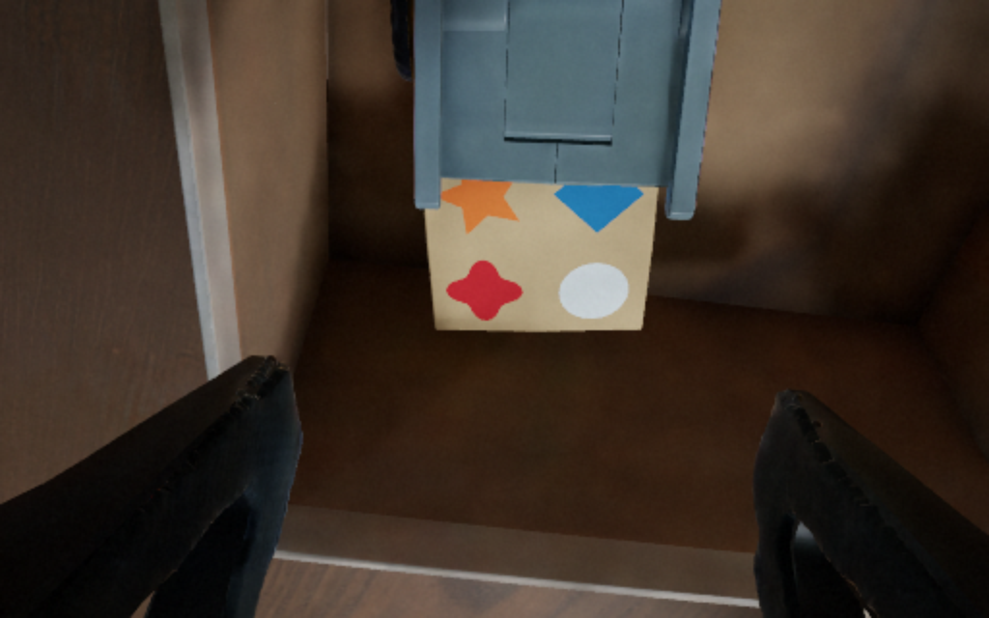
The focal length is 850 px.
Prompt: Point (x=495, y=31): how far in front of the fingers, along the direction the hand points?
Response: 57mm forward.

Prompt: Fingers closer to point (x=821, y=132) or point (x=2, y=199)?
Response: Nearer: point (x=821, y=132)

